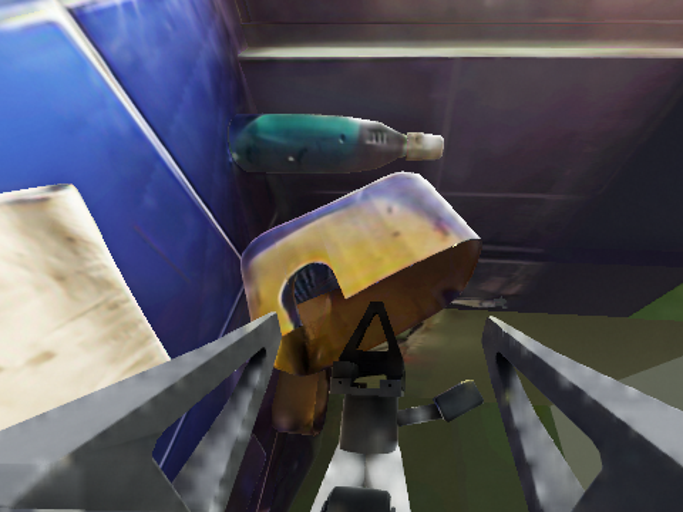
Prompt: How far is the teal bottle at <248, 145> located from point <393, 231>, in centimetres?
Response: Close to 25.7 cm.

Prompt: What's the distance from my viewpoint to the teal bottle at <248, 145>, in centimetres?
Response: I'd estimate 36.3 cm.

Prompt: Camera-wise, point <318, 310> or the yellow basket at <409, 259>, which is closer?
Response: The closer one is the yellow basket at <409, 259>.

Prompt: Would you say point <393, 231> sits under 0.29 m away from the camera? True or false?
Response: True

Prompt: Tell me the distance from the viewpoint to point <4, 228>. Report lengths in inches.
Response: The camera is 7.2 in from point <4, 228>.

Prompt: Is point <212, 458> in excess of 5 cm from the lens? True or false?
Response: True

